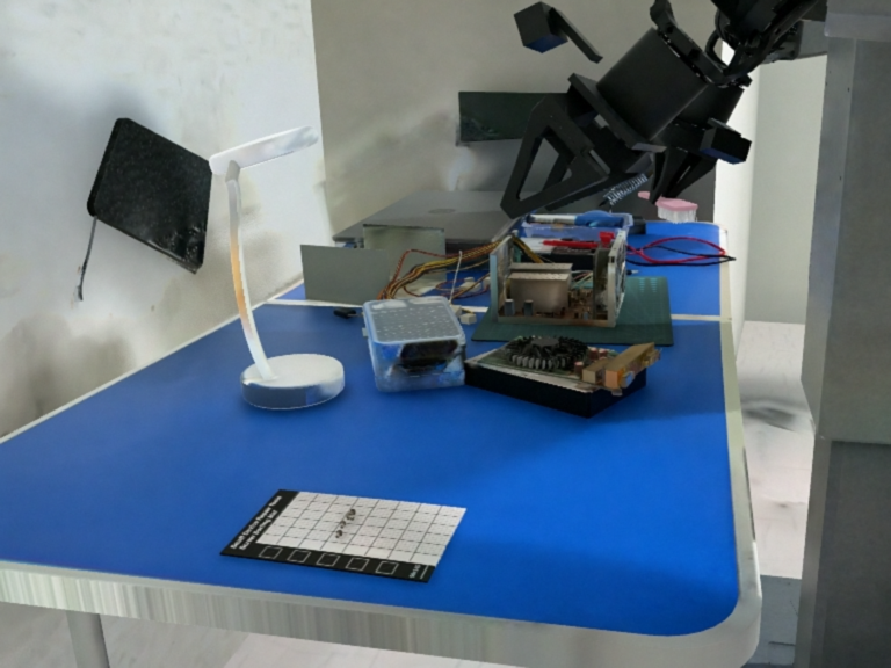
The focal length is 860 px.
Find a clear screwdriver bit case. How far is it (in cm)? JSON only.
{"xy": [420, 348], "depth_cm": 80.2}
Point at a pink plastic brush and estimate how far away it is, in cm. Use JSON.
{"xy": [679, 209], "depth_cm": 93.1}
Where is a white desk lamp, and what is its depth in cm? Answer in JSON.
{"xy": [261, 389], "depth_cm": 78.0}
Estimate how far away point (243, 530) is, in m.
0.578
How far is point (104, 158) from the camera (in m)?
1.110
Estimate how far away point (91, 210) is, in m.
1.087
